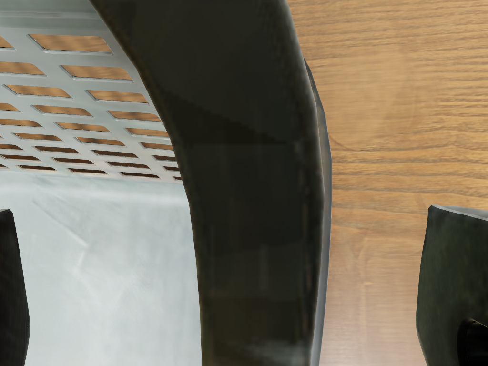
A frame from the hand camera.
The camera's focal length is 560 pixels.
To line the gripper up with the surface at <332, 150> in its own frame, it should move 6.5 cm right and 9.4 cm down.
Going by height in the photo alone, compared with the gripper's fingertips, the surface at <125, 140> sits higher.
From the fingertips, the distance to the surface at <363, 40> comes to 37.3 cm.
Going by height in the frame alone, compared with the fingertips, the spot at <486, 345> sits lower.
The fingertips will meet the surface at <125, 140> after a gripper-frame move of 5.9 cm left, 5.2 cm down and 21.4 cm forward.
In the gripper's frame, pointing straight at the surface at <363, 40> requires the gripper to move down.
